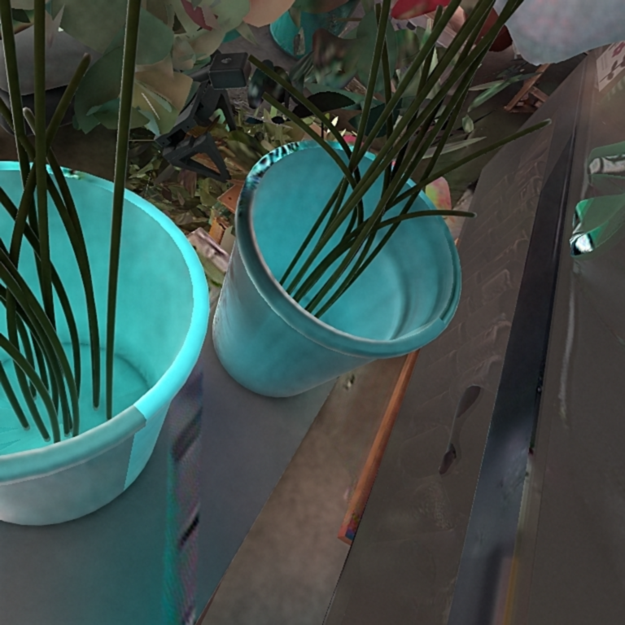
### What depth would a depth sensor at the camera report for the point at <381, 302>? Round it.
around 46 cm

### Need to know the nearer one: the point at <110, 500> or the point at <180, 330>.
the point at <180, 330>

### Tell me how far into the scene the point at <17, 445> sits, measured from the camera. Round it.
around 38 cm

### Which is the closer of the two, the point at <38, 114> or the point at <3, 573>?
the point at <38, 114>

### Tell me how far it is between the point at <180, 330> and the point at <3, 573>. Round it.
around 24 cm

